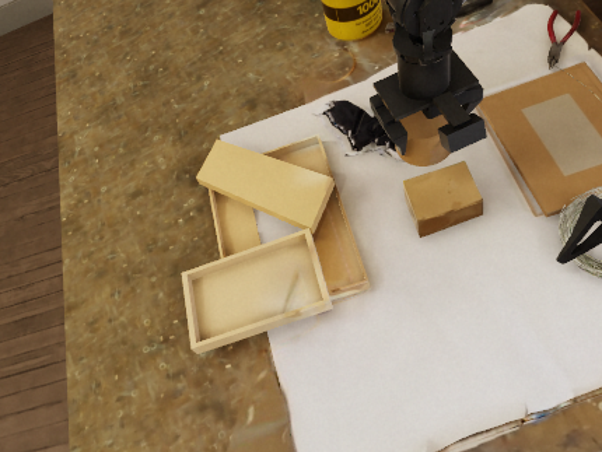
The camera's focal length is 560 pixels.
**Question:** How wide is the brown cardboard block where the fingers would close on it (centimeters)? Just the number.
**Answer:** 9.5

